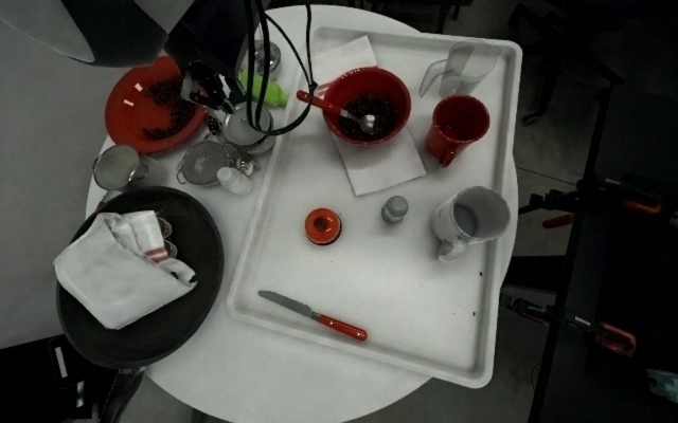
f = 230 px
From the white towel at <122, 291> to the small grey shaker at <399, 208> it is four hundred ninety-one millimetres.
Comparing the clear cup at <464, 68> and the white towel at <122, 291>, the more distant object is the clear cup.
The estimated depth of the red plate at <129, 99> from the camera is five hundred forty-seven millimetres.
